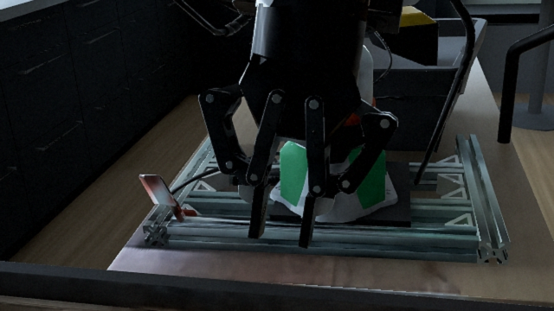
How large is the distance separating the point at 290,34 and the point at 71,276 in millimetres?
378

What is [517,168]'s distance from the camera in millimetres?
1050

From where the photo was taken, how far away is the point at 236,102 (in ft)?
1.37

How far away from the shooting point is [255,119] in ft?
1.34

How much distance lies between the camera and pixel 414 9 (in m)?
1.04

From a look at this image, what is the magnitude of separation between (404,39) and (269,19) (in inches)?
27.11

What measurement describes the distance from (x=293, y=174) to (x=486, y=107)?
0.66m

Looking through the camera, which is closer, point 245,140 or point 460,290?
point 460,290

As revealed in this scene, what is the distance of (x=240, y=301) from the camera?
0.57 meters

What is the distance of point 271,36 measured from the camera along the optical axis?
1.230ft

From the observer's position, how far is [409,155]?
1122 millimetres

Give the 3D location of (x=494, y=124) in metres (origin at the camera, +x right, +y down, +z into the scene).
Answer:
(0.447, -0.063, 1.237)

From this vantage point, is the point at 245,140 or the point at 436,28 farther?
the point at 245,140

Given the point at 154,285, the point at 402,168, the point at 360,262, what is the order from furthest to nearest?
the point at 402,168, the point at 360,262, the point at 154,285

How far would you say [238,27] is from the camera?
0.63 m

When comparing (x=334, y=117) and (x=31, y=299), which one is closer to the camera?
(x=334, y=117)

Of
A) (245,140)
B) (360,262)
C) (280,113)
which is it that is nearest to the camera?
(280,113)

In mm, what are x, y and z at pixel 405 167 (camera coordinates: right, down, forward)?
(210, 19, 984)

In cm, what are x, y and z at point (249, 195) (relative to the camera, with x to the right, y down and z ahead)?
(-1.9, 2.8, 41.8)

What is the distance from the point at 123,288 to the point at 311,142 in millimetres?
303

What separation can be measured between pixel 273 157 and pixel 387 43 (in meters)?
0.65

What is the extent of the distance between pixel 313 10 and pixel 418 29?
0.70 m

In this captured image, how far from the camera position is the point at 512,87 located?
3.625ft
